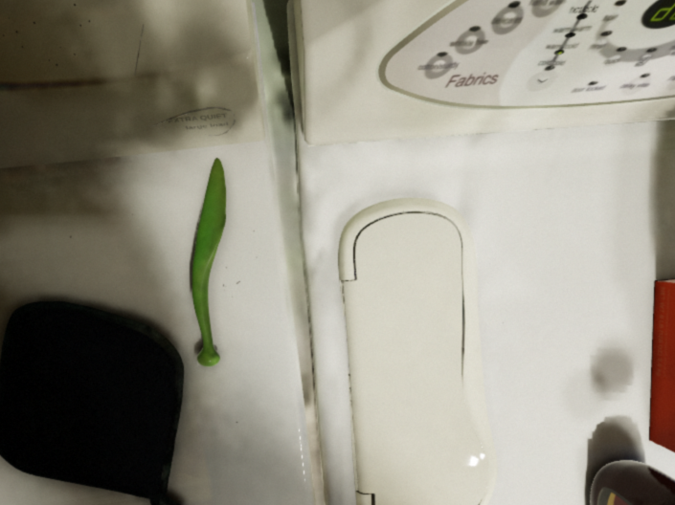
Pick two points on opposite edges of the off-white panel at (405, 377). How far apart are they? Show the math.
Physical size ~ 9.9 cm
Edge pixels: (350, 384), (462, 371)
Apparent size = sqrt((462 - 350)**2 + (384 - 371)**2) = 113 px
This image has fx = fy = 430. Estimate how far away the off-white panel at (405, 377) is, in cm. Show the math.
Depth = focal length * physical size / apparent size = 430 * 9.9 / 113 = 37.7 cm
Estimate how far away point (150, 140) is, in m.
0.343
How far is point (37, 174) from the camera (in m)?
0.356
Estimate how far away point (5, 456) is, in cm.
38.8
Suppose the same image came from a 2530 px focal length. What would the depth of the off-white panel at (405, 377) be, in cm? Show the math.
Depth = focal length * physical size / apparent size = 2530 * 9.9 / 113 = 221.7 cm
